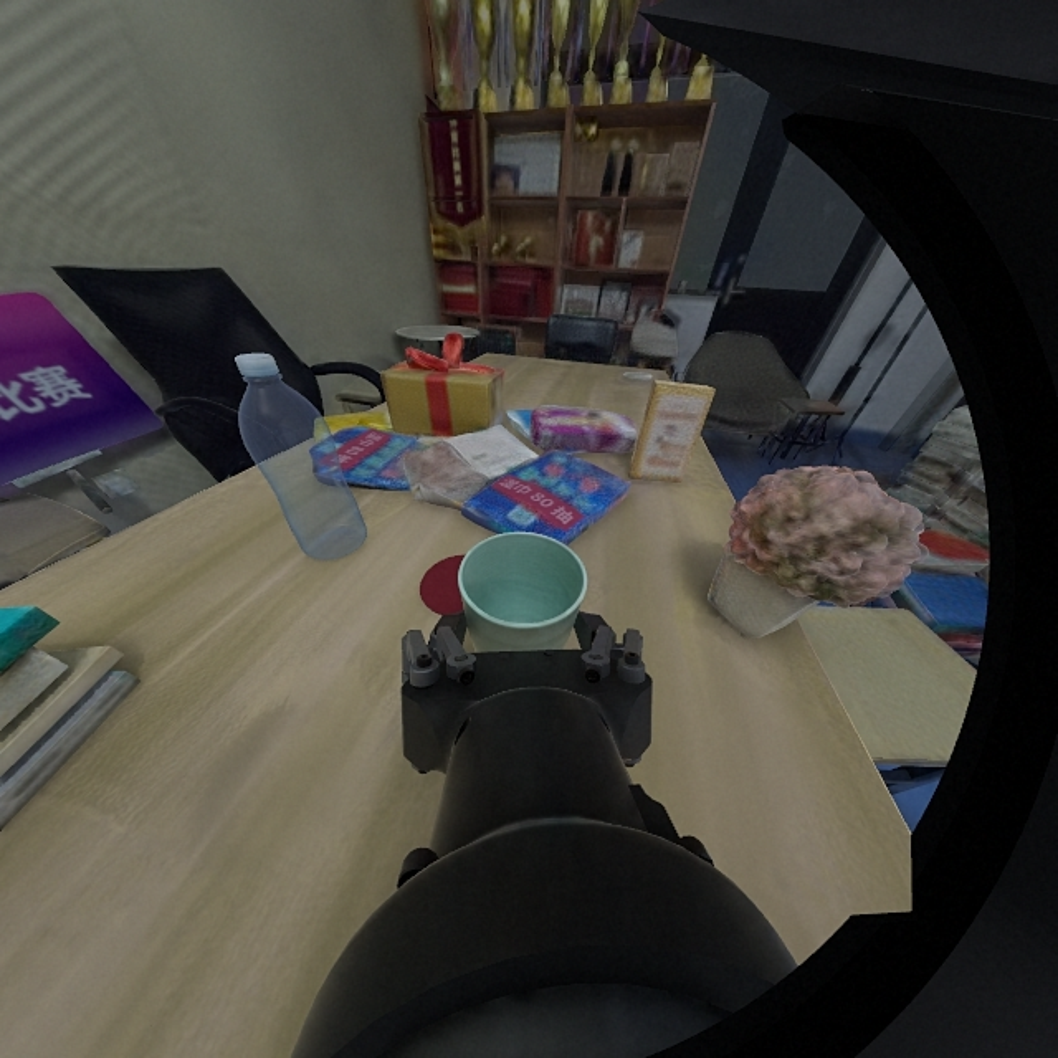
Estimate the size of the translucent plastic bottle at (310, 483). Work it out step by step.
Physical size ≈ 19.3 cm
Edge pixels: (257, 377), (346, 555)
Size in the image = √((346 - 257)² + (555 - 377)²) = 199 px
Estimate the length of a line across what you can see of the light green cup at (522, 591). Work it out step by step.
Physical size ≈ 7.3 cm
Edge pixels: (461, 593), (586, 589)
Size in the image = √((586 - 461)² + (593 - 589)²) = 125 px
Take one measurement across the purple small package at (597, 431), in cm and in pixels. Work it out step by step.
Physical size ≈ 21.4 cm
Edge pixels: (530, 427), (636, 434)
Size in the image = √((636 - 530)² + (434 - 427)²) = 106 px
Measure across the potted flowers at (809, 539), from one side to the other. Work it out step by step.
Physical size ≈ 11.3 cm
Edge pixels: (786, 469), (830, 603)
Size in the image = √((830 - 786)² + (603 - 469)²) = 141 px
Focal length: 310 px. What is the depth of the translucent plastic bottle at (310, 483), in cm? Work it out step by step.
Depth = focal length × physical size / size in the image = 310 × 19.3 / 199 = 30.1 cm
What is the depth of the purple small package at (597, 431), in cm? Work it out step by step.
Depth = focal length × physical size / size in the image = 310 × 21.4 / 106 = 62.6 cm
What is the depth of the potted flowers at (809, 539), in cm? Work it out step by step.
Depth = focal length × physical size / size in the image = 310 × 11.3 / 141 = 24.8 cm
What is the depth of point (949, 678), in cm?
59.7
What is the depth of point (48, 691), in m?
0.22
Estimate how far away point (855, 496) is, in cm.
22.6
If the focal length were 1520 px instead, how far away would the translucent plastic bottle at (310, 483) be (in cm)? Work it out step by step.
Depth = focal length × physical size / size in the image = 1520 × 19.3 / 199 = 147.4 cm
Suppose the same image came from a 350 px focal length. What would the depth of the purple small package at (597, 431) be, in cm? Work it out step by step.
Depth = focal length × physical size / size in the image = 350 × 21.4 / 106 = 70.7 cm
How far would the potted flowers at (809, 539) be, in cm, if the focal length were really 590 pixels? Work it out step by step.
Depth = focal length × physical size / size in the image = 590 × 11.3 / 141 = 47.3 cm
